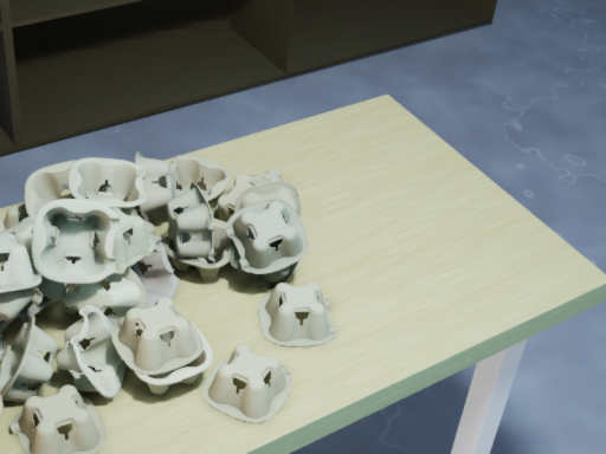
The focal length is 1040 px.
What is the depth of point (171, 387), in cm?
137.5
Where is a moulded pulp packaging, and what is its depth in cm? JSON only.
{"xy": [83, 176], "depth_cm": 148.4}
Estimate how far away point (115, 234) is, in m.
1.372
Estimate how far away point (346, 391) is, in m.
1.396
